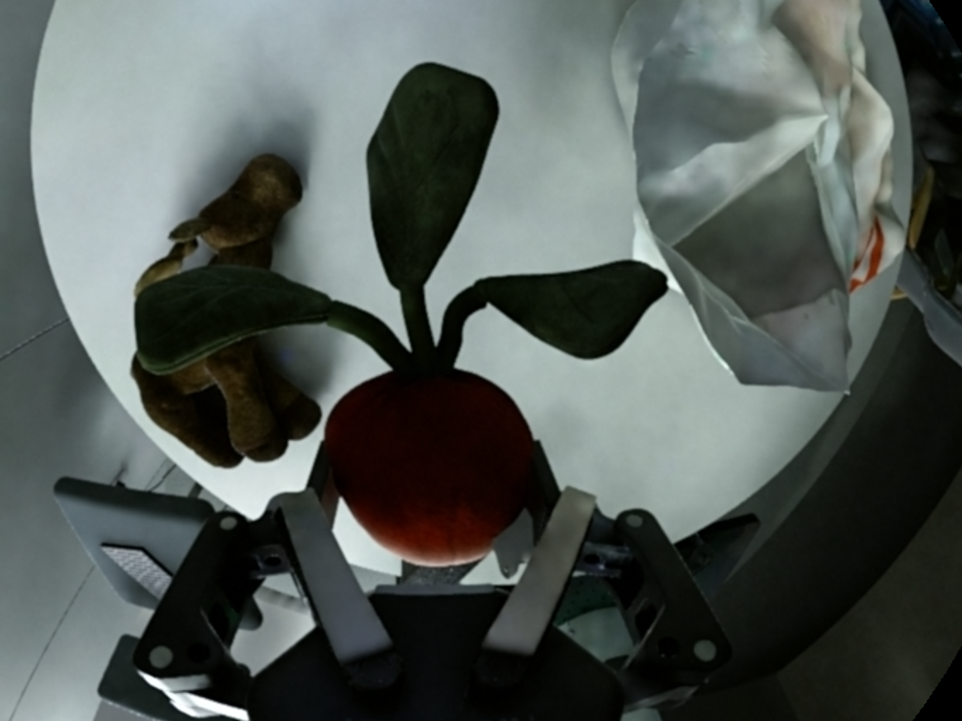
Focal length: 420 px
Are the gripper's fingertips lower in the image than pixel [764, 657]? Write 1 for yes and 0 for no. 0
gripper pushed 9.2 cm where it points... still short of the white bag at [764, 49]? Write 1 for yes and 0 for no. 0
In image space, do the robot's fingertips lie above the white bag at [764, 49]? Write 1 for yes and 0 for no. 0
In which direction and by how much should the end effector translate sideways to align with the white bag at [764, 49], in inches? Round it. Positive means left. -8
